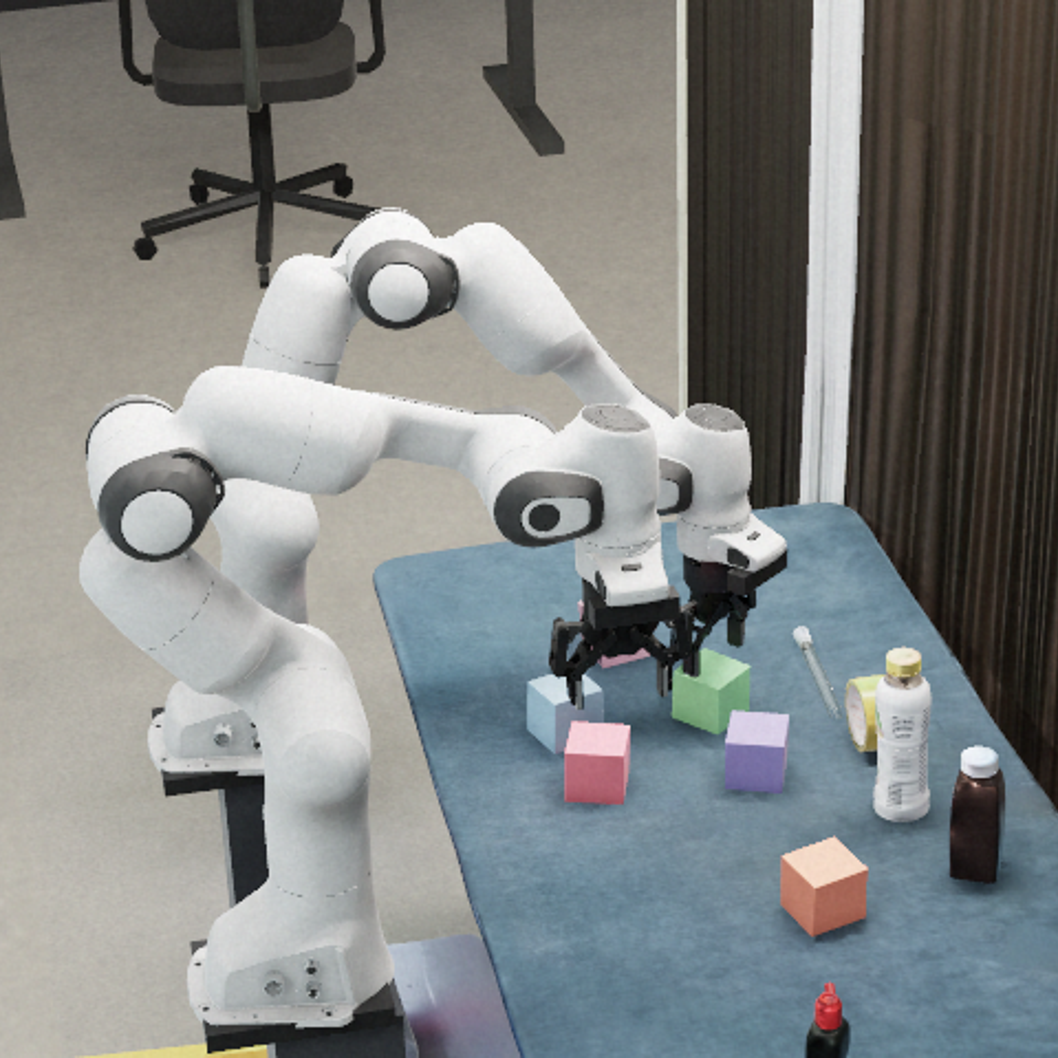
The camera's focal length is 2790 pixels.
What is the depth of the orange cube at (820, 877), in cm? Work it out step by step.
Physical span: about 9.5 cm
Opposite edges: (809, 846), (838, 927)
Span in pixels = sqrt((838 - 809)^2 + (927 - 846)^2) = 86 px
Depth = focal length * physical span / span in pixels = 2790 * 9.5 / 86 = 308.2 cm
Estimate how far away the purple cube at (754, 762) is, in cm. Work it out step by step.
Physical span: about 9.6 cm
Opposite edges: (752, 791), (759, 712)
Span in pixels = sqrt((759 - 752)^2 + (791 - 712)^2) = 79 px
Depth = focal length * physical span / span in pixels = 2790 * 9.6 / 79 = 339.0 cm
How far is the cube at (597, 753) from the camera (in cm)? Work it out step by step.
Physical span: about 9.5 cm
Opposite edges: (597, 722), (597, 801)
Span in pixels = 801 - 722 = 79 px
Depth = focal length * physical span / span in pixels = 2790 * 9.5 / 79 = 335.5 cm
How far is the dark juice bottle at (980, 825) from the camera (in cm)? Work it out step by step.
Physical span: about 6.0 cm
Opposite edges: (950, 825), (1004, 825)
Span in pixels = 1004 - 950 = 54 px
Depth = focal length * physical span / span in pixels = 2790 * 6.0 / 54 = 310.0 cm
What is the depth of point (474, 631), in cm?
371.1
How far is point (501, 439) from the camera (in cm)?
284.5
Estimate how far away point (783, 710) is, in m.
3.513
